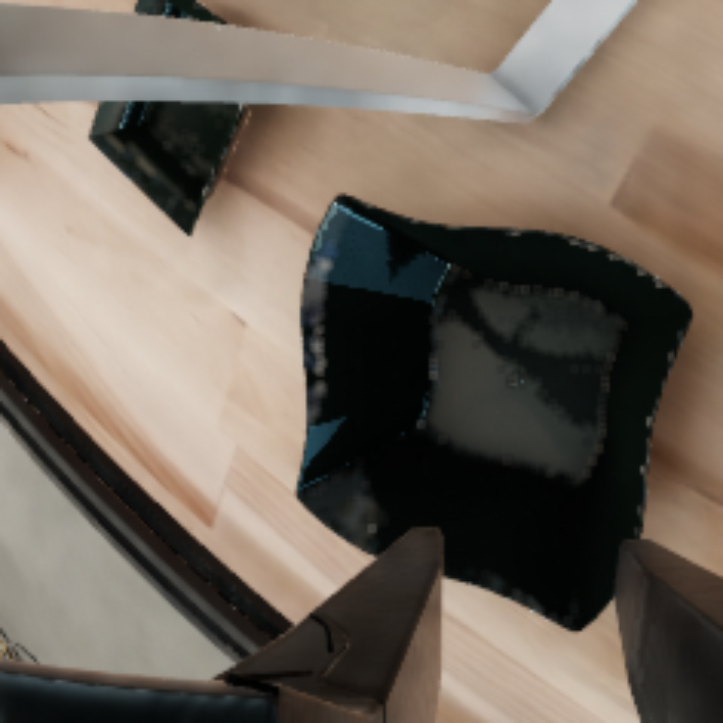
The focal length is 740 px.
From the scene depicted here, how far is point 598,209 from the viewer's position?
0.544 ft

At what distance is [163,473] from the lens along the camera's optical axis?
286 millimetres

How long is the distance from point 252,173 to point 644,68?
121mm

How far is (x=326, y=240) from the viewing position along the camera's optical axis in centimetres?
17.1

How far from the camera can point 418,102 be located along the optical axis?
0.12m

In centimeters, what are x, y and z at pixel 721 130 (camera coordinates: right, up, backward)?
(7.8, 5.2, -14.5)

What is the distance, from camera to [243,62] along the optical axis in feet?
0.29

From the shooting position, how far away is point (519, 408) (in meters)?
0.19

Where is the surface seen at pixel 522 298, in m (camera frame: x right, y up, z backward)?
(0.040, 0.016, -0.182)

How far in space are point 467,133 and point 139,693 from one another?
169mm

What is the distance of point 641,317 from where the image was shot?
0.15 m

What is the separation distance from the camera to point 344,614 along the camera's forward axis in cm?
7.0

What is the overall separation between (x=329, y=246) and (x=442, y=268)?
33 mm

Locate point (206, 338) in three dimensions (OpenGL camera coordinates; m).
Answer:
(-0.053, 0.008, -0.251)

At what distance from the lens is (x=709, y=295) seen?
0.16 meters
